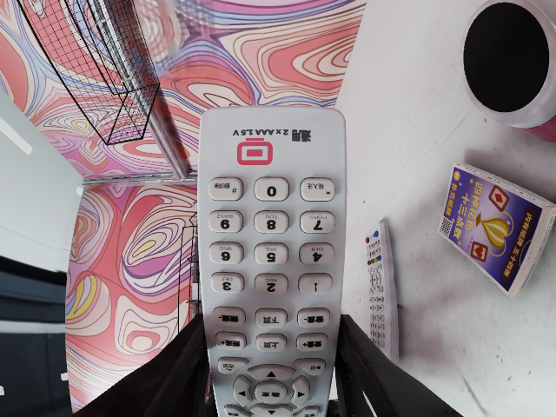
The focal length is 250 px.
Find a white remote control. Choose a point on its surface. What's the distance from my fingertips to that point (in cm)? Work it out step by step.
Where the fingertips would meet: pixel (273, 325), depth ≈ 9.5 cm
White remote control: pixel (280, 364), depth ≈ 8.0 cm
Forward = object depth − fingertip depth = 8.0 − 9.5 = -1.5 cm
Right of the fingertips ≈ 0.3 cm
Down from the fingertips ≈ 1.0 cm
Distance = √(forward² + right² + down²) = √((-1.5)² + 0.3² + 1.0²) = 1.8 cm
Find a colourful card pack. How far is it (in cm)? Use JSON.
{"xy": [491, 233], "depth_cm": 11.3}
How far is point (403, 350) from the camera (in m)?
0.229
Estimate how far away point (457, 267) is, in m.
0.163
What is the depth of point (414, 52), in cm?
19.7
